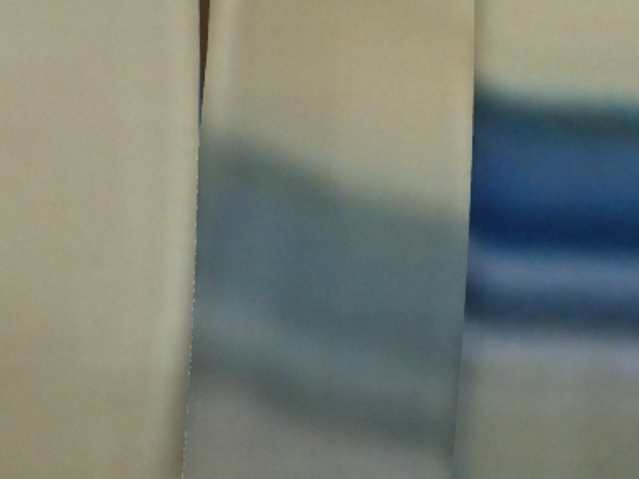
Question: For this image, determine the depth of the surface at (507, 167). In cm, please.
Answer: Its depth is about 8.0 centimetres.

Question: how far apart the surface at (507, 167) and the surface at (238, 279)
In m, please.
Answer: Approximately 0.022 metres.

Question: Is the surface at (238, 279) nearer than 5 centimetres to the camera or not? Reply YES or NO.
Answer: NO.

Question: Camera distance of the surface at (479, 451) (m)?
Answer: The camera is 0.078 metres from the surface at (479, 451).

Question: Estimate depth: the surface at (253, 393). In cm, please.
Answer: Maybe 7.6 centimetres.

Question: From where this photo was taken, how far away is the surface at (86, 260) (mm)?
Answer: Somewhere near 76 millimetres.

